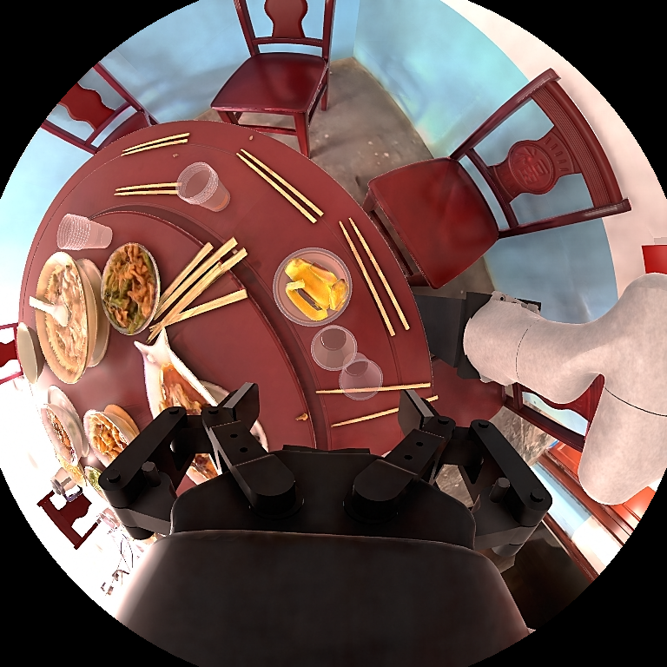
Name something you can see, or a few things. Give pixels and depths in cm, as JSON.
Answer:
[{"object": "white fish-shaped dish", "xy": [161, 347], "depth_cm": 37.7}, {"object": "dark red chair", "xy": [150, 120], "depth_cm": 67.8}, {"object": "yellow banana peel", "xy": [335, 294], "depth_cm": 36.2}]

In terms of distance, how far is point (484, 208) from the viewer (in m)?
0.715

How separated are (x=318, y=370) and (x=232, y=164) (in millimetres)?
440

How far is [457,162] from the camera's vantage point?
2.238 feet

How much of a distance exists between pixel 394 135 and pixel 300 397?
4.545 feet

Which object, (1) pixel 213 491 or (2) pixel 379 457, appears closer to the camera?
(1) pixel 213 491

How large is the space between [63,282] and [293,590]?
0.729 m

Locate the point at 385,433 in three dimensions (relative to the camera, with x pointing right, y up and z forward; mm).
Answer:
(108, -210, 482)

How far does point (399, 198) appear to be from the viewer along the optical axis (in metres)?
0.710

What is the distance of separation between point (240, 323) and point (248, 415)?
0.305m

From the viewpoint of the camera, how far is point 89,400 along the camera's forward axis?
425 mm

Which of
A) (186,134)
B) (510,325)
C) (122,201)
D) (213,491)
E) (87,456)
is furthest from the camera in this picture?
(87,456)

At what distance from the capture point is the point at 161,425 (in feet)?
0.254

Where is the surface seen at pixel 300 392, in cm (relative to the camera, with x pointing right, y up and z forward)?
(-5.7, -10.5, 42.5)

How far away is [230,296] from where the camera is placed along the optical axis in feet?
1.264

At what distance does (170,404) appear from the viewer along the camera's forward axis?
1.331 feet

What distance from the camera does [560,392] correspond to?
21.1cm

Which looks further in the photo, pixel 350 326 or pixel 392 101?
pixel 392 101
